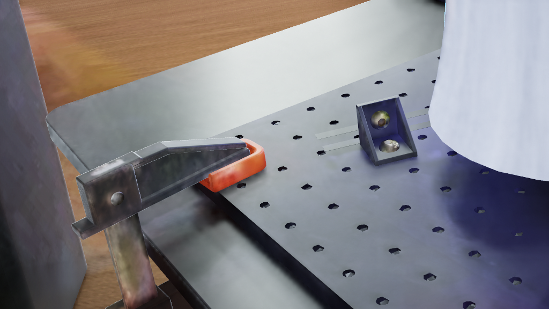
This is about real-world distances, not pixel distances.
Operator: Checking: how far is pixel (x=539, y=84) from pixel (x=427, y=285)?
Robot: around 9.7 centimetres
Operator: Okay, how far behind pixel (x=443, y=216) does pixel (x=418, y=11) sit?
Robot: around 26.9 centimetres
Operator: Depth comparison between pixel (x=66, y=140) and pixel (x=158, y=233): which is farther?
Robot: pixel (x=66, y=140)
